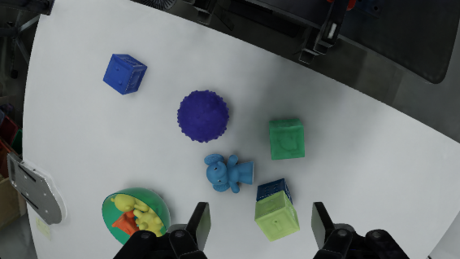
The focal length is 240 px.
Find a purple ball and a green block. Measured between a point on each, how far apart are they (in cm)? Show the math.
Purple ball: at (197, 111), depth ~ 34.6 cm
Green block: at (283, 146), depth ~ 37.8 cm
Offset across the image ~ 14.0 cm
Depth offset = 37.8 - 34.6 = 3.2 cm
Distance = sqrt(offset across the image**2 + depth offset**2) = sqrt(14.0**2 + 3.2**2) = 14.4 cm
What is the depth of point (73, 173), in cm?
46.3
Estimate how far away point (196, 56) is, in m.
0.416
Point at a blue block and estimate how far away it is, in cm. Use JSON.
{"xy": [119, 72], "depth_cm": 37.2}
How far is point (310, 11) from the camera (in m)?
0.301
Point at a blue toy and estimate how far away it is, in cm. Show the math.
Position in the image: (236, 173)
Edges: (205, 172), (253, 175)
Size in pixels = sqrt((253 - 205)**2 + (175 - 172)**2) = 48 px
True size ~ 8.6 cm
Depth = focal length * true size / size in pixels = 240 * 8.6 / 48 = 43.0 cm
